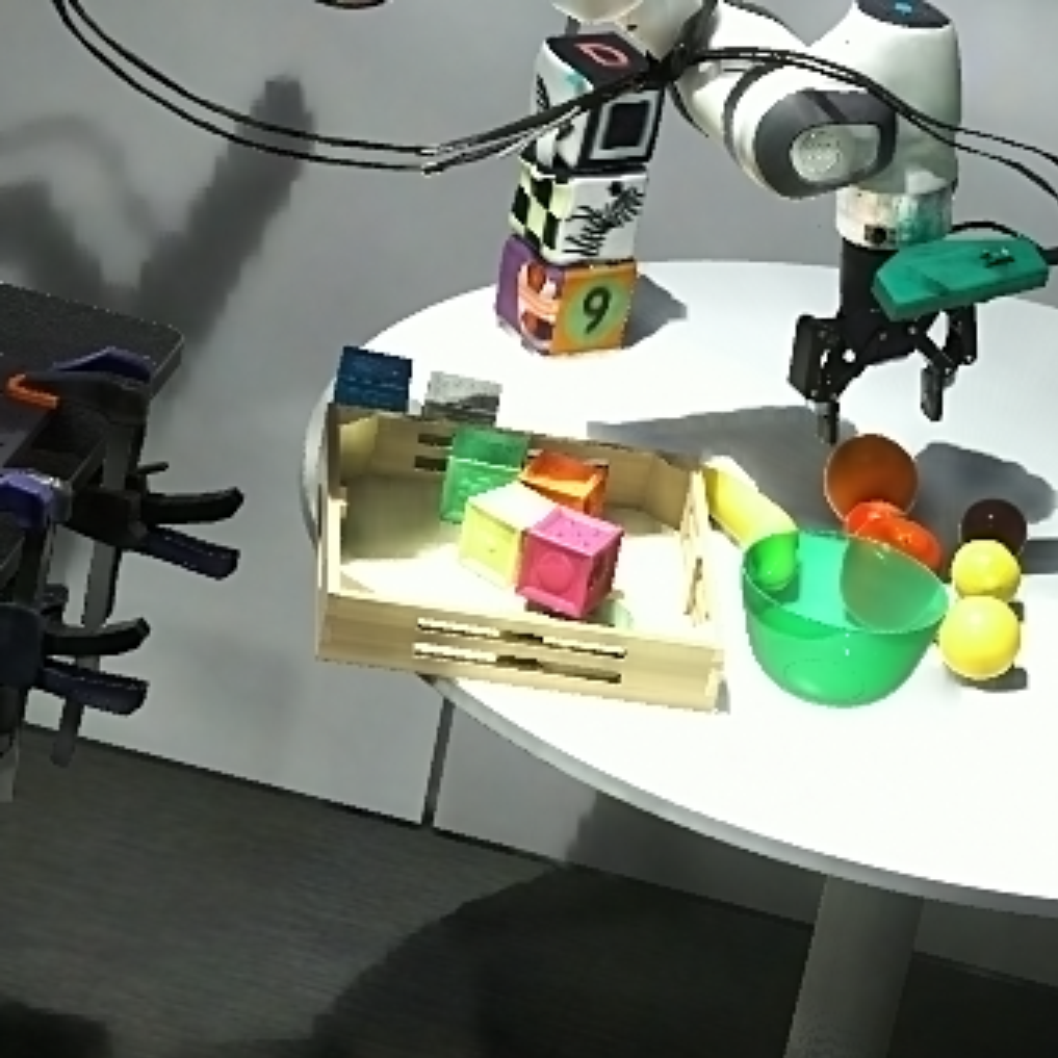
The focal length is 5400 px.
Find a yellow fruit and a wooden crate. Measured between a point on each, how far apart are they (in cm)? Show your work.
Yellow fruit: at (981, 638), depth: about 383.9 cm
Wooden crate: at (376, 491), depth: about 393.7 cm
Gap in the image plane: about 45.1 cm
Depth gap = 393.7 - 383.9 = 9.8 cm
Distance = sqrt(gap in the image plane^2 + depth gap^2) = sqrt(45.1^2 + 9.8^2) = 46.2 cm
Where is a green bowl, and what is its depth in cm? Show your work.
Pixel: (809, 600)
Edges: (746, 619), (945, 619)
Span in pixels = 945 - 746 = 199 px
Physical span: about 13.9 cm
Distance from the camera = focal length * physical span / span in pixels = 5400 * 13.9 / 199 = 377.2 cm
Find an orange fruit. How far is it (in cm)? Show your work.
Pixel: (894, 466)
Edges: (824, 480), (917, 470)
Span in pixels = sqrt((917 - 824)^2 + (480 - 470)^2) = 94 px
Physical span: about 7.0 cm
Distance from the camera = focal length * physical span / span in pixels = 5400 * 7.0 / 94 = 402.1 cm
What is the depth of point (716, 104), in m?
3.86
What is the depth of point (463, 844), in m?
4.96
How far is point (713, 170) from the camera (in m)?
4.63
